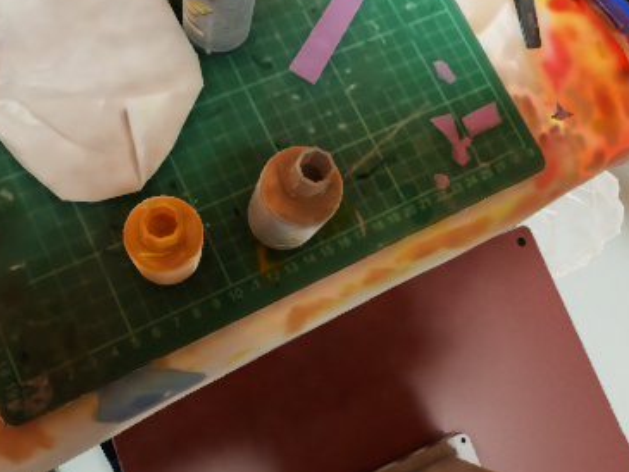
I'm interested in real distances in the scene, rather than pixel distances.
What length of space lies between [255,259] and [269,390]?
413 millimetres

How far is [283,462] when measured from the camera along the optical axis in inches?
24.85

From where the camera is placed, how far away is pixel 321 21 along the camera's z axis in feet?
0.975

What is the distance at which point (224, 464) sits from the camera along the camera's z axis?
2.024 feet

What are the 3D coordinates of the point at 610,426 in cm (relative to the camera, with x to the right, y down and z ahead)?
(37.0, 23.8, 72.8)

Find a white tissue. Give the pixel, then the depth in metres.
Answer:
(90, 21), 0.258 metres

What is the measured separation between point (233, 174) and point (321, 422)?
1.484 feet

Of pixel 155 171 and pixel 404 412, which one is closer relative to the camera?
pixel 155 171

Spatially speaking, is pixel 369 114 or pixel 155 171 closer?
pixel 155 171

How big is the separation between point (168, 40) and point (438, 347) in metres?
0.538

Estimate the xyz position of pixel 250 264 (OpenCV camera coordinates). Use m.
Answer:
(-0.031, 0.013, 0.265)

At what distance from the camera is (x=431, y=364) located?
2.272ft

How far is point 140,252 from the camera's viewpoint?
207 millimetres

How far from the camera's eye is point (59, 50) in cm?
25.0

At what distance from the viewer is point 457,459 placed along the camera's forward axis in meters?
0.647

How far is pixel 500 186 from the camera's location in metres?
0.303

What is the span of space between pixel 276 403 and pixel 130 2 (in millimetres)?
487

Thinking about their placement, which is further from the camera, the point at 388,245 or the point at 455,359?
the point at 455,359
